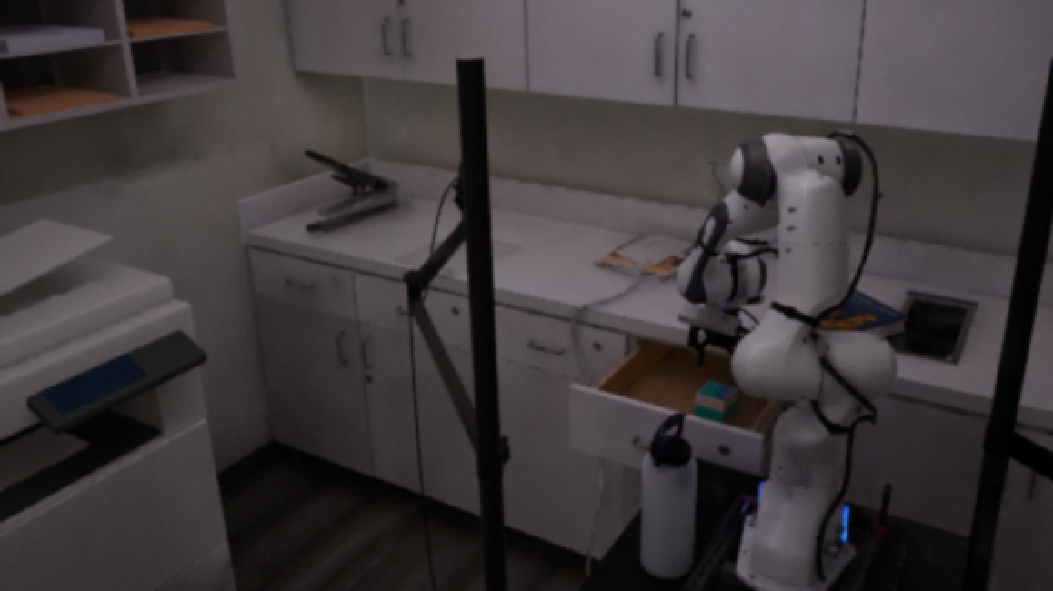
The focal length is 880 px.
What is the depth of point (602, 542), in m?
2.427
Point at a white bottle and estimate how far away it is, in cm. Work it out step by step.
Position in the image: (659, 513)
Edge pixels: (642, 515), (694, 516)
Size in the image = sqrt((694 - 642)**2 + (516 - 515)**2) = 52 px
Real size ~ 8.6 cm
Distance from the camera = focal length * real size / size in the image = 880 * 8.6 / 52 = 145.5 cm
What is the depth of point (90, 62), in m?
2.114
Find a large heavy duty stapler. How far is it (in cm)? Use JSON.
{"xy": [351, 215], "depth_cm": 287.9}
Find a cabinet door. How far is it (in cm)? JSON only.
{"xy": [762, 39], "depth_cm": 208.2}
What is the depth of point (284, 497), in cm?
291.3
